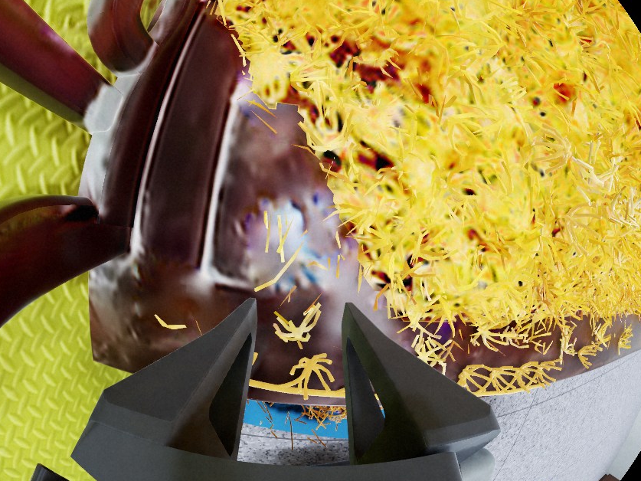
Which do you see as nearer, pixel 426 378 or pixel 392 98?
pixel 426 378

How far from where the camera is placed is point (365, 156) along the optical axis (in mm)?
134

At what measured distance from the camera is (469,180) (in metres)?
0.119

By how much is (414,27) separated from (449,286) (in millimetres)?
134

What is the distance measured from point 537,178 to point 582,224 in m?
0.035

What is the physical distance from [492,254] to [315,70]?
14.1 centimetres

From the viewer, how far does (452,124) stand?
0.336 ft

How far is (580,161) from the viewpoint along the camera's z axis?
0.275 feet

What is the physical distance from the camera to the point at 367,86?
136mm

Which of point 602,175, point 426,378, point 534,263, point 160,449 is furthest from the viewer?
point 534,263

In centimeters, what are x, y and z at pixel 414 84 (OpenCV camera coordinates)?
(4.8, -7.7, 11.6)

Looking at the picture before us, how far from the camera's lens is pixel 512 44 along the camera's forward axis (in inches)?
3.71

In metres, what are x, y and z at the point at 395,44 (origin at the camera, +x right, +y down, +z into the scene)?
(0.039, -0.098, 0.110)

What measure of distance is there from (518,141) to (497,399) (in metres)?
0.765

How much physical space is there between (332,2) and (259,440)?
68.4 centimetres

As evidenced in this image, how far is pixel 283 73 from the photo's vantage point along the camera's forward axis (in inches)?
5.29

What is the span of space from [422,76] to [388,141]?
0.039 meters

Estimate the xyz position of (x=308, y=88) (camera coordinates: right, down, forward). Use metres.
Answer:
(-0.005, -0.081, 0.131)

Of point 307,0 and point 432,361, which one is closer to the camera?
point 307,0

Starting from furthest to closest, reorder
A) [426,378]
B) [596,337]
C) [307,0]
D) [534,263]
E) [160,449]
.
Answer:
[596,337]
[534,263]
[307,0]
[426,378]
[160,449]

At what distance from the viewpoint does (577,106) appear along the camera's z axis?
8.8cm

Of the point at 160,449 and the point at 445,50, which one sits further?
the point at 445,50

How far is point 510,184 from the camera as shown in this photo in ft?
0.340
